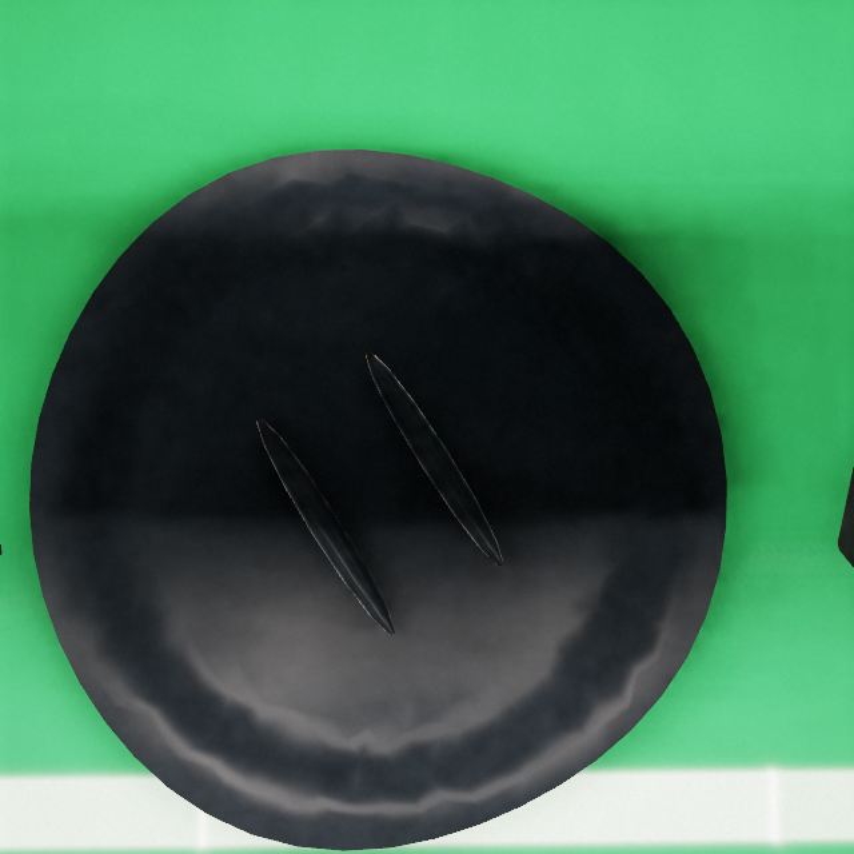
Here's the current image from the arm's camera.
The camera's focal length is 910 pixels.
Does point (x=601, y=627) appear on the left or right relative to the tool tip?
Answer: right
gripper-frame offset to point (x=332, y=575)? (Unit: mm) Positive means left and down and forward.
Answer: [11, 22, 7]
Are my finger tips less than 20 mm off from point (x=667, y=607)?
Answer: Nope.
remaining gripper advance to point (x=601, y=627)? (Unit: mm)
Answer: 6
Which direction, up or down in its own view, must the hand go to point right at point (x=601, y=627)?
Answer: down
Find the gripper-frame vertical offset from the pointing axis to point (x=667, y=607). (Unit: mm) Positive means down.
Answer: 26
